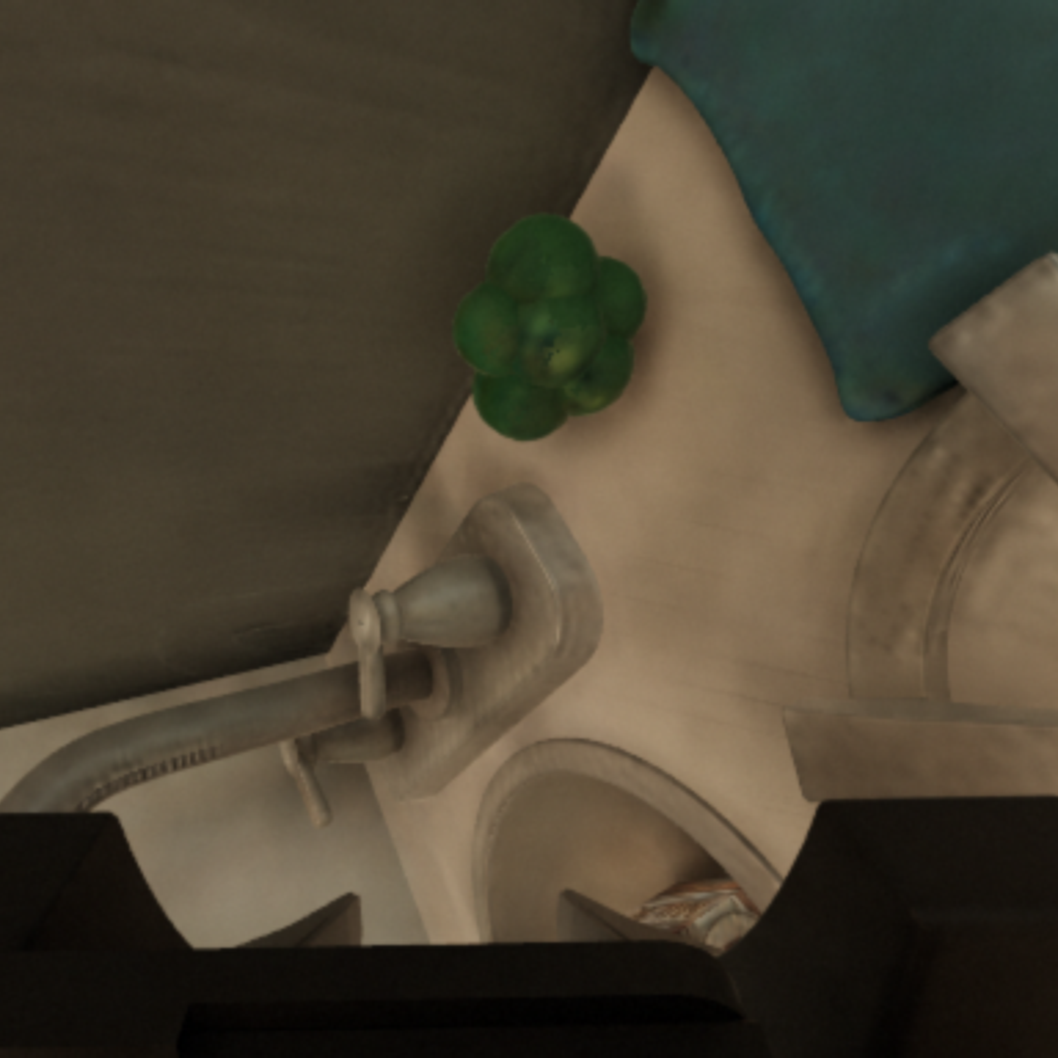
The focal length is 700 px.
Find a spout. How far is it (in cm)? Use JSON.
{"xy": [81, 778], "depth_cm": 18.0}
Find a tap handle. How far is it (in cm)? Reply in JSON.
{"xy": [455, 588], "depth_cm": 20.1}
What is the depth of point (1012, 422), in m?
0.10
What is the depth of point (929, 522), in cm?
11.8
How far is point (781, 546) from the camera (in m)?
0.15
